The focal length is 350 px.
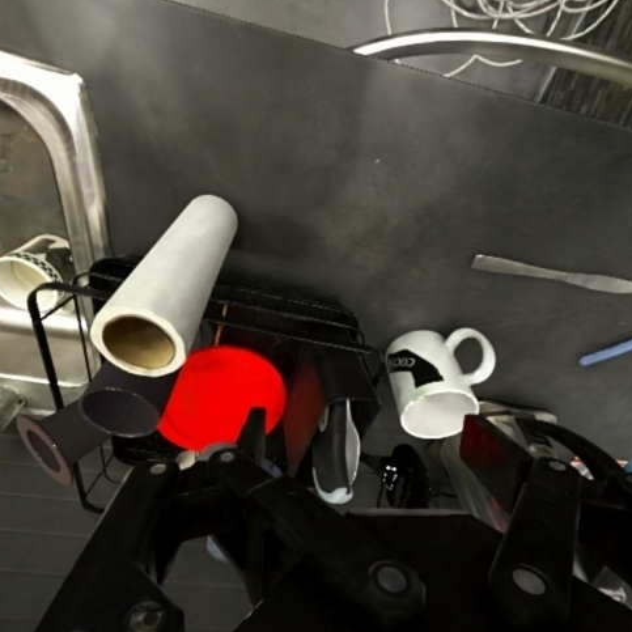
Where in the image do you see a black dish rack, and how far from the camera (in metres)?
[223, 321], 0.284 metres

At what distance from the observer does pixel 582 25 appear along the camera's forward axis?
0.981 meters

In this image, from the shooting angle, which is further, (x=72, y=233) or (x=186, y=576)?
(x=186, y=576)

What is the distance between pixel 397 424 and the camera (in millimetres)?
569

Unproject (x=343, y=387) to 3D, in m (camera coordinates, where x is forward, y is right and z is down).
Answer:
(0.302, 0.023, 0.064)

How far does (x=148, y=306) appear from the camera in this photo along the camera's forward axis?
182 millimetres

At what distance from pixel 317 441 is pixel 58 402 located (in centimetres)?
26.5

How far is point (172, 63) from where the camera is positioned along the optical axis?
11.30 inches

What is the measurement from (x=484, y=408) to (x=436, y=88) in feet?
1.402

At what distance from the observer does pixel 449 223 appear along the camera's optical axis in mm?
373

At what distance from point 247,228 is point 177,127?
0.107 meters

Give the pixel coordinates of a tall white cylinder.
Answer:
(156,322)

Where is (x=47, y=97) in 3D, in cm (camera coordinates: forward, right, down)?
(29.1, -22.5, -18.1)

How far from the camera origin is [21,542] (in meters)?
0.455

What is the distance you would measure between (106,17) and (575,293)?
53.5cm

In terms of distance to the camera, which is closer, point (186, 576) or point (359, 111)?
point (359, 111)

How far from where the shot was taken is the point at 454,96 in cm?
30.8

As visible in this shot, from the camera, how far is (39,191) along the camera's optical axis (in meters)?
0.460

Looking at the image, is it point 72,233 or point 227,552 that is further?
point 72,233

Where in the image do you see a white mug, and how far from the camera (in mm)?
(414, 365), 409 mm

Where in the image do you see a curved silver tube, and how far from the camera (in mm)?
[442, 43], 356 mm
